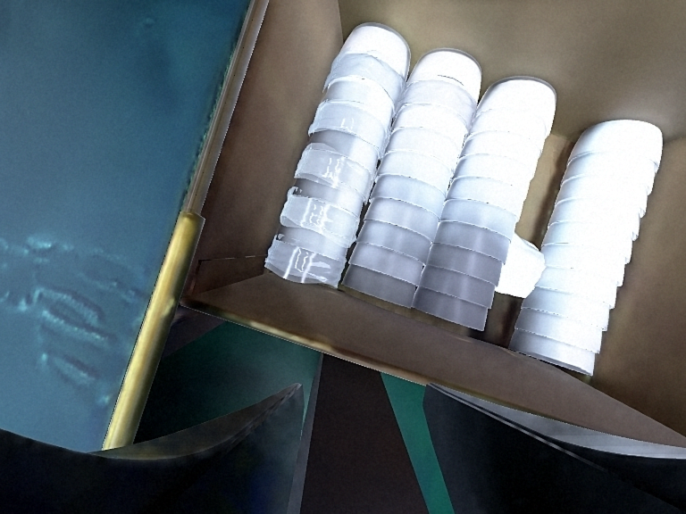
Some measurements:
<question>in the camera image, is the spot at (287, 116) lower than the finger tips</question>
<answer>no</answer>
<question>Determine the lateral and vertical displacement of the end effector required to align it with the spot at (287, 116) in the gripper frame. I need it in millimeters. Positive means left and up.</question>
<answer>78, 73</answer>
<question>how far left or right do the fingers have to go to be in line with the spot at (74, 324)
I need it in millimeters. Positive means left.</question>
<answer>135</answer>
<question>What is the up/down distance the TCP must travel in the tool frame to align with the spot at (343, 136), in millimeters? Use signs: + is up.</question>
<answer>44</answer>
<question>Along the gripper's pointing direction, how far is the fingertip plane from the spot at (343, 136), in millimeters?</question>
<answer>394</answer>
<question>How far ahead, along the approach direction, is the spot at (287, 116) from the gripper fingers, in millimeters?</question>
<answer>350</answer>
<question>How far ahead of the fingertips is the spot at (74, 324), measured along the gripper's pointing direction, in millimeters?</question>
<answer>40</answer>
